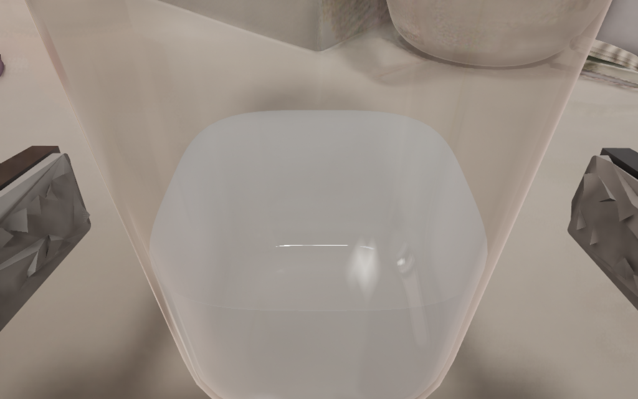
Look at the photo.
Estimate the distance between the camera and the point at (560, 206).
About 191 millimetres.
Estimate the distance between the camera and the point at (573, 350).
About 137 millimetres.
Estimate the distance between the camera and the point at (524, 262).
About 166 millimetres.
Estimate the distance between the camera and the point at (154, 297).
About 153 millimetres.
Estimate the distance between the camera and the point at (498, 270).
About 162 millimetres.
